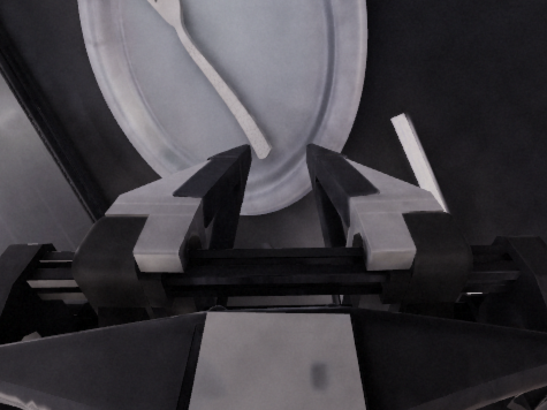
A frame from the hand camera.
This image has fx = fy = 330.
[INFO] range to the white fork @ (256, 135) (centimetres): 24.3
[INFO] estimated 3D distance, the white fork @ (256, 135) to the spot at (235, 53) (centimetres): 6.0
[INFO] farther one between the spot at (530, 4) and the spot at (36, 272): spot at (530, 4)
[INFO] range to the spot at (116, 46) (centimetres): 29.1
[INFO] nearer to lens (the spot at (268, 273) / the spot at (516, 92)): spot at (268, 273)
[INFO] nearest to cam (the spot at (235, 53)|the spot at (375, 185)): spot at (375, 185)
